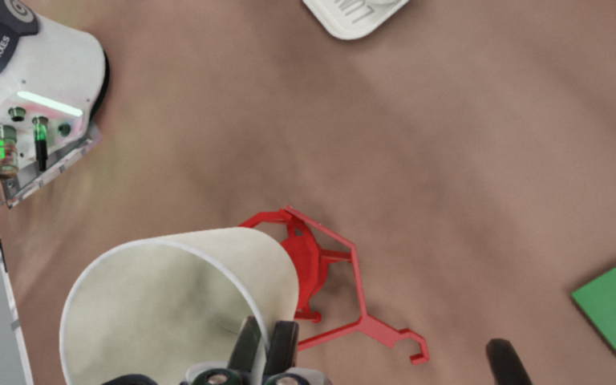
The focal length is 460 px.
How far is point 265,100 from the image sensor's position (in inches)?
19.92

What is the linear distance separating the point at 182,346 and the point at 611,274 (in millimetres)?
315

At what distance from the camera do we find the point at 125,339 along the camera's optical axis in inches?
7.26

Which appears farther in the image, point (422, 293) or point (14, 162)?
point (14, 162)

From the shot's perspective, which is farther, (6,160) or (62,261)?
(62,261)

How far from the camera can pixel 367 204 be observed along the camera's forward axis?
0.440 m

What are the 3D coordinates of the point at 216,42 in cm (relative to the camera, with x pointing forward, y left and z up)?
(54.7, 10.8, 17.7)

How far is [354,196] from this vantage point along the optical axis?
0.446 meters

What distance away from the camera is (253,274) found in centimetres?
15.6

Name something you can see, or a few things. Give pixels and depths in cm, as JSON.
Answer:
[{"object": "red hanger", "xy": [313, 276], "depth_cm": 35.5}]

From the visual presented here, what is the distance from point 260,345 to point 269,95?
39.7 cm

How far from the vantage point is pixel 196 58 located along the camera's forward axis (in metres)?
0.554

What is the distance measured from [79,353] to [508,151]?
361 millimetres

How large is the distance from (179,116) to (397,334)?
13.86 inches

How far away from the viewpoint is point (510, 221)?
0.390 meters

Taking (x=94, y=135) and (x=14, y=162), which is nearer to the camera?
(x=14, y=162)

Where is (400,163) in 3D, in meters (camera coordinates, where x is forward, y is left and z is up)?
(0.435, -0.087, 0.028)

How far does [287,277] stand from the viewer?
19.5 cm
